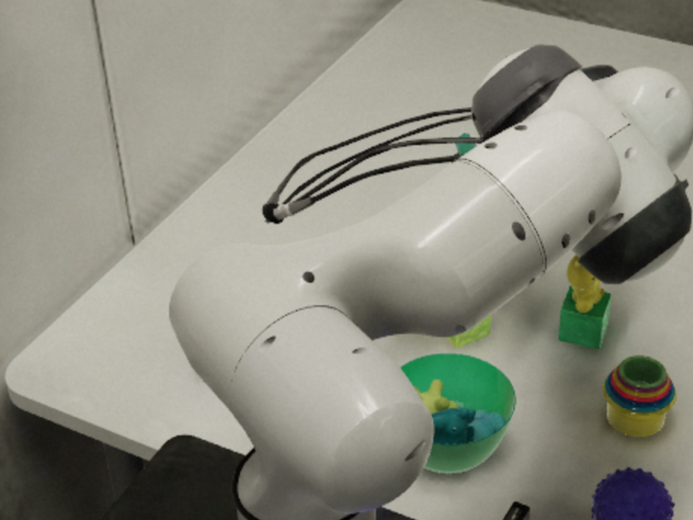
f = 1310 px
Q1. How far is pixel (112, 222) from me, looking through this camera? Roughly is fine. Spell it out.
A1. six feet

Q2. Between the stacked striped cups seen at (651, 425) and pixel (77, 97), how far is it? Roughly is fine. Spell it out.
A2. three feet

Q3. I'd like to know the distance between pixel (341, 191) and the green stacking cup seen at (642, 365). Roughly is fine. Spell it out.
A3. two feet

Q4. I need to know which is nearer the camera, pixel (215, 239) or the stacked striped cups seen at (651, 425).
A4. the stacked striped cups seen at (651, 425)

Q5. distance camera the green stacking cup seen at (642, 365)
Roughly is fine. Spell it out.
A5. five feet

